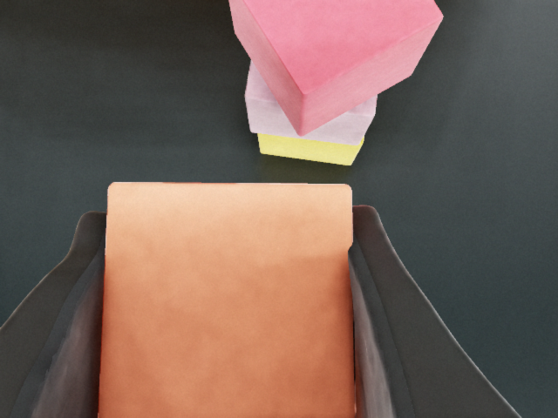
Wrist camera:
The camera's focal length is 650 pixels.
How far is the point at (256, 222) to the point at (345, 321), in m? 0.018 m.
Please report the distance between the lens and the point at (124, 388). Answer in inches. 3.4 in.
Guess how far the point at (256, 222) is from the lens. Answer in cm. 9.1 cm.
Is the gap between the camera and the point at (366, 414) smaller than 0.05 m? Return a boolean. False
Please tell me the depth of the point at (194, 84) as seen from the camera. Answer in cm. 24.8 cm.
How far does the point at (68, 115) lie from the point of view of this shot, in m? 0.245 m.
